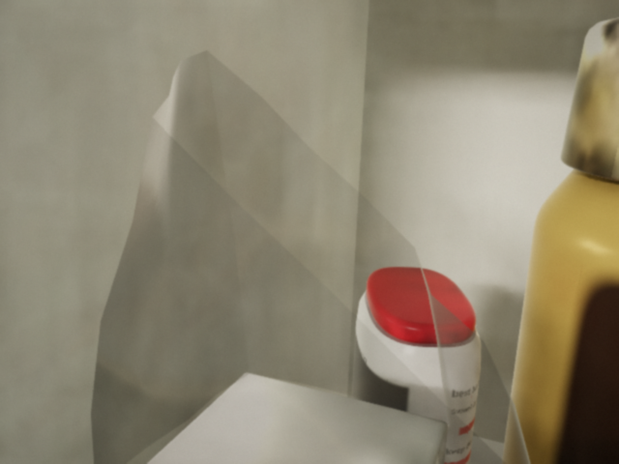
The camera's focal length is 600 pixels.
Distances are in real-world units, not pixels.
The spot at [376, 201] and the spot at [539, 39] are 9.9 cm apart.
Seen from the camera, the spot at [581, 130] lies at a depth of 13.9 cm.
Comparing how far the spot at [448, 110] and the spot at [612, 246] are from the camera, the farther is the spot at [448, 110].
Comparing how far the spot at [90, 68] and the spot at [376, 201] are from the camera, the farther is the spot at [376, 201].
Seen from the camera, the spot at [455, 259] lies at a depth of 28.2 cm.
